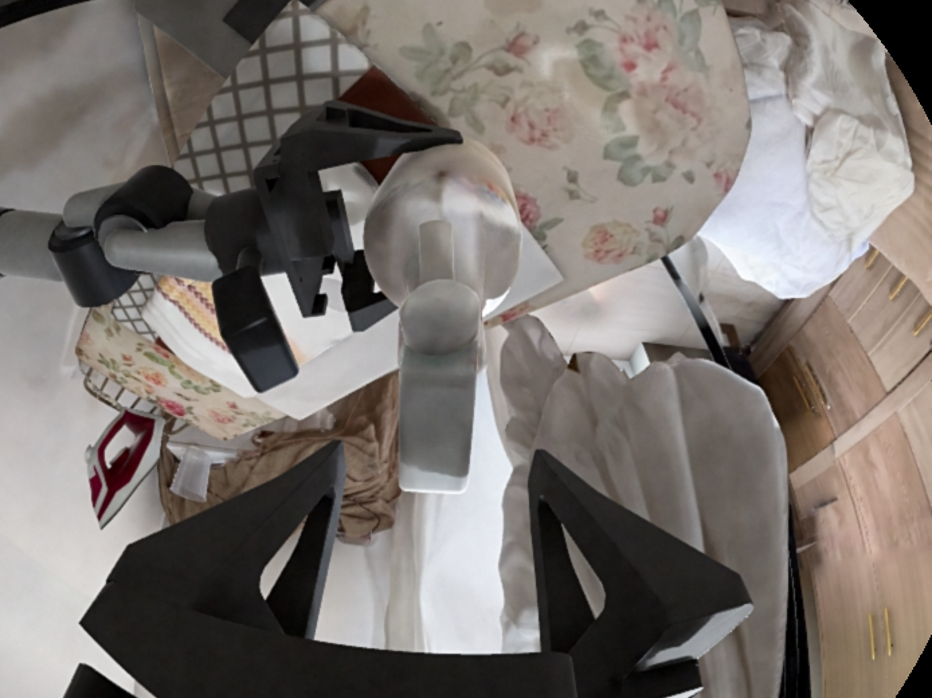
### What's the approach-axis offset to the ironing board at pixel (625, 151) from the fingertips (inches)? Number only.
9.3

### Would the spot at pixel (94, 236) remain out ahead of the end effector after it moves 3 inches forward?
Yes.

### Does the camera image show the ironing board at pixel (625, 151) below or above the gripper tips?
Above.

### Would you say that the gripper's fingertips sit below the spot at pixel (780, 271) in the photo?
Yes.

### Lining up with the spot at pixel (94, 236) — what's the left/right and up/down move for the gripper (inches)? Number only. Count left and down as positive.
(8.6, -2.8)

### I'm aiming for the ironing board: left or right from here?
right

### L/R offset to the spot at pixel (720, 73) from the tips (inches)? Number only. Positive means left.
-8.7

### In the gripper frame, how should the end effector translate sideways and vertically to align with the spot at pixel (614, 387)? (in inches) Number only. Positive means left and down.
(-7.3, 4.5)

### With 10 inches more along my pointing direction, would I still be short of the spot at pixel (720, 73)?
No.

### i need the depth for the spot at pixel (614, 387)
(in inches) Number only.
15.0

